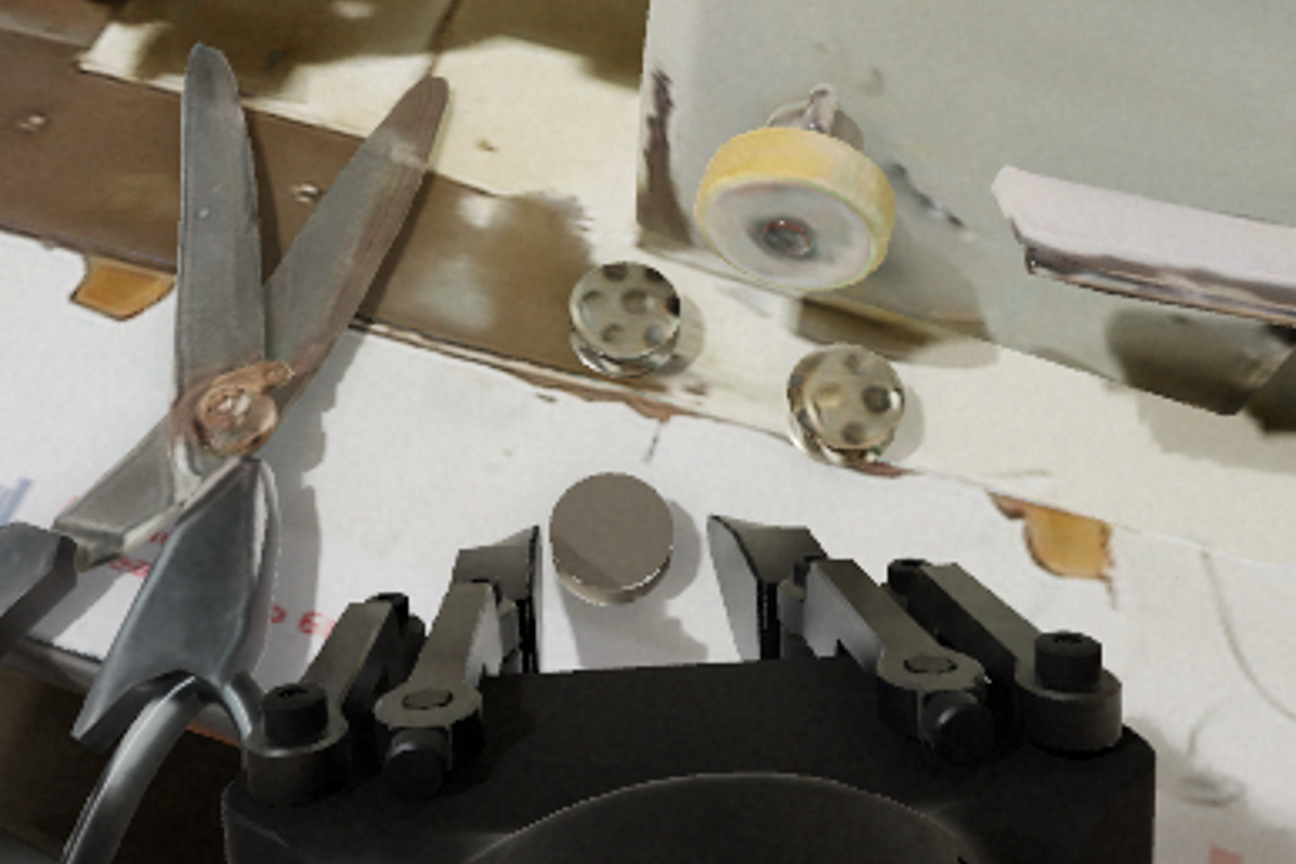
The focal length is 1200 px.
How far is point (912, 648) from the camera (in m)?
0.13
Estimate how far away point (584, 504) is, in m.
0.24
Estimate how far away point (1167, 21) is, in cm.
18.9
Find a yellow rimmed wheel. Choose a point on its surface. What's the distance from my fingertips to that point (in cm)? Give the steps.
Where the fingertips would meet: at (624, 536), depth: about 23.6 cm
Yellow rimmed wheel: at (788, 212), depth: about 21.8 cm
Ahead = object depth - fingertip depth = 21.8 - 23.6 = -1.8 cm
Right of the fingertips: about 2.9 cm
Down from the fingertips: about -6.1 cm
Total distance = sqrt(ahead^2 + right^2 + down^2) = sqrt((-1.8)^2 + 2.9^2 + (-6.1)^2) = 7.0 cm
